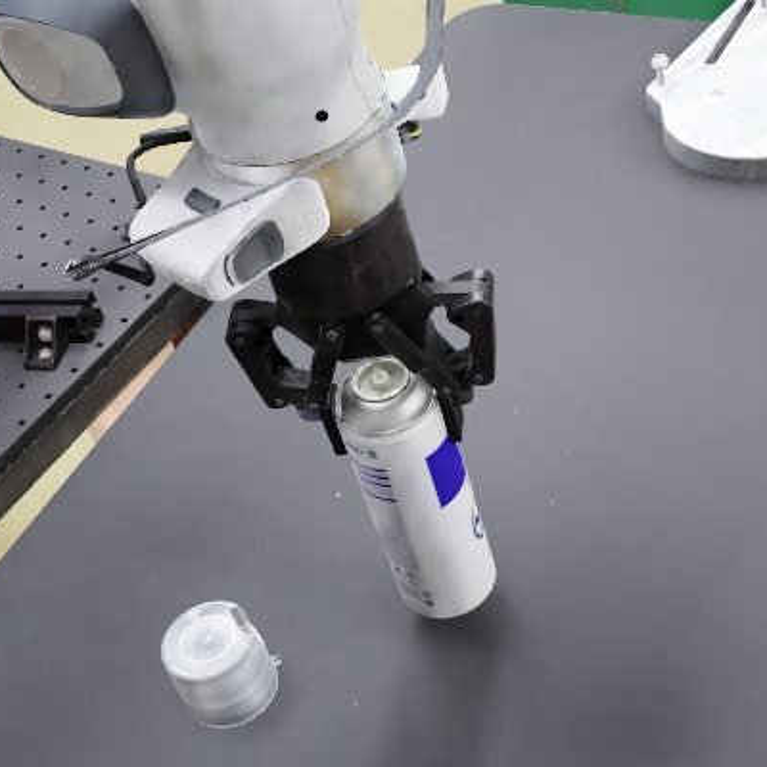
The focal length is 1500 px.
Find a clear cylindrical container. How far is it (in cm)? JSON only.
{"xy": [229, 681], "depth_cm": 88.5}
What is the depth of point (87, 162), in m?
1.365
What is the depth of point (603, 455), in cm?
100.3
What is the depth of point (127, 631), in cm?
98.3
